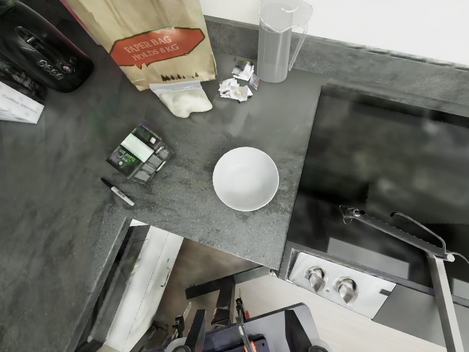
The straight-line distance between the black appliance at (49, 56) and the white bowl at (242, 179) is 689 mm.
For the dark box at (134, 165) versus the clear plastic jug at (268, 68), the deeper object is the clear plastic jug.
The white bowl at (242, 179) has a width of 173 mm.
In camera coordinates, the white bowl at (242, 179) has a depth of 498 mm.
